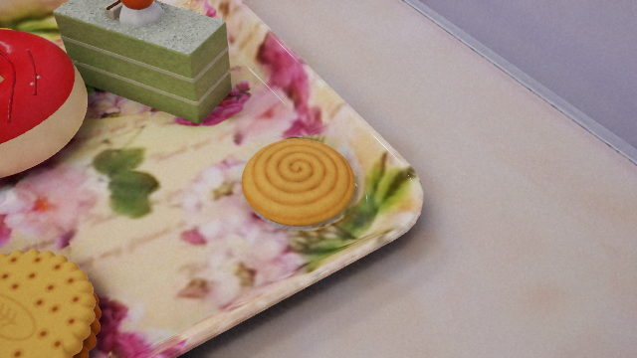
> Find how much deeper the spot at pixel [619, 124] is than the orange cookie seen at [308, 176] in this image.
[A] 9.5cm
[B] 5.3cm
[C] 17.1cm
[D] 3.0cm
B
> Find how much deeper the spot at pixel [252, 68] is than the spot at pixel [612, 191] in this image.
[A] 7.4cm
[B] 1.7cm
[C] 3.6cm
C
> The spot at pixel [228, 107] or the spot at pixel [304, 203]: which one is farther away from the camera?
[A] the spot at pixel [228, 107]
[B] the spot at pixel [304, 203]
A
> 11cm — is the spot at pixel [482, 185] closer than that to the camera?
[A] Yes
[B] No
B
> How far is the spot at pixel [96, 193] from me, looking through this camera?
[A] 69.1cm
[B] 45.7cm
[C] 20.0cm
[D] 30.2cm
C
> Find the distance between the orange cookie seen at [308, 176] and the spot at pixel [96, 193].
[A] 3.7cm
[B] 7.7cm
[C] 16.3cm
B
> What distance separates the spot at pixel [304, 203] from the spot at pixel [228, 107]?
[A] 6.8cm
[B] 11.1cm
A
